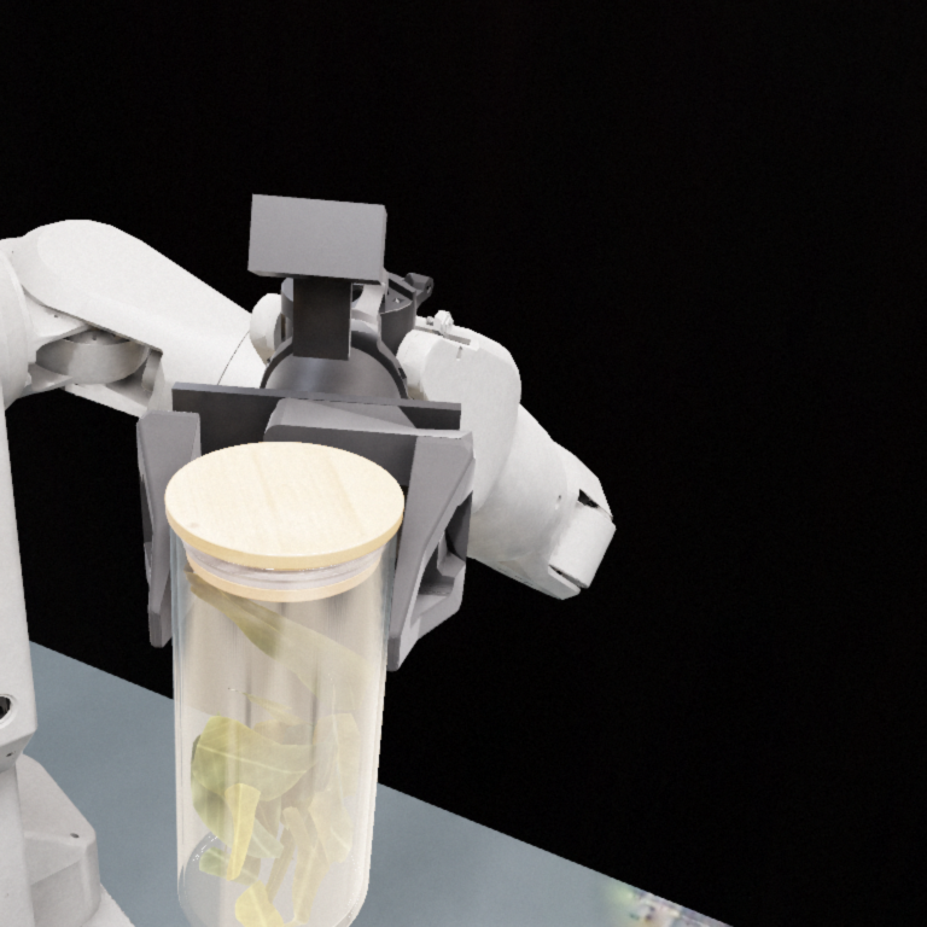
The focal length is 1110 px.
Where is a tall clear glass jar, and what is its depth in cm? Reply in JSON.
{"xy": [268, 717], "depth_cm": 31.6}
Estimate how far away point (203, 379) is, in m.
0.888
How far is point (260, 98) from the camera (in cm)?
154.1
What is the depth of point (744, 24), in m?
1.236
